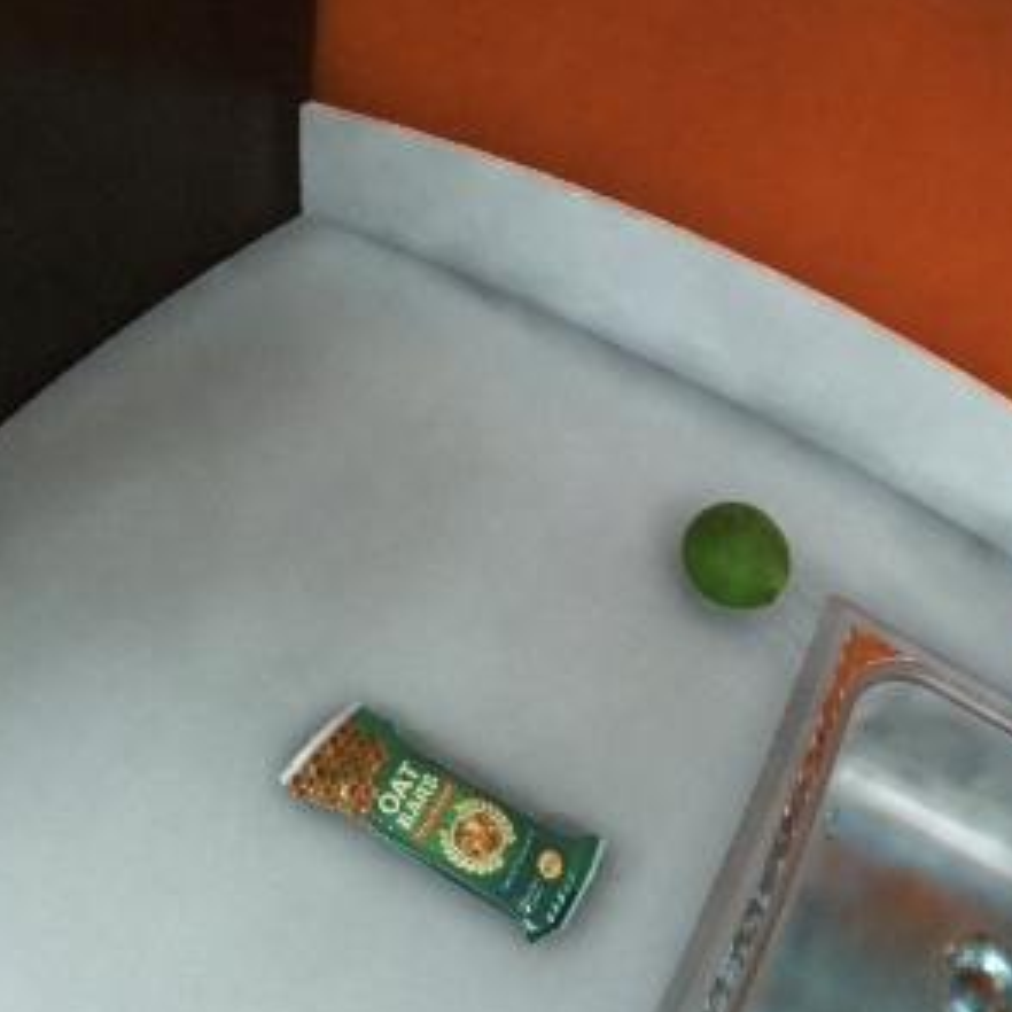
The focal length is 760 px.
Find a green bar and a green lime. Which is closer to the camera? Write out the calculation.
Green bar: pixel (456, 814), depth ≈ 30.6 cm
Green lime: pixel (748, 566), depth ≈ 38.5 cm
Depths: 30.6 < 38.5
Closer to the camera: green bar
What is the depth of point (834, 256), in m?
0.434
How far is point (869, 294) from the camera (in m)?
0.442
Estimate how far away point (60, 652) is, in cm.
31.9
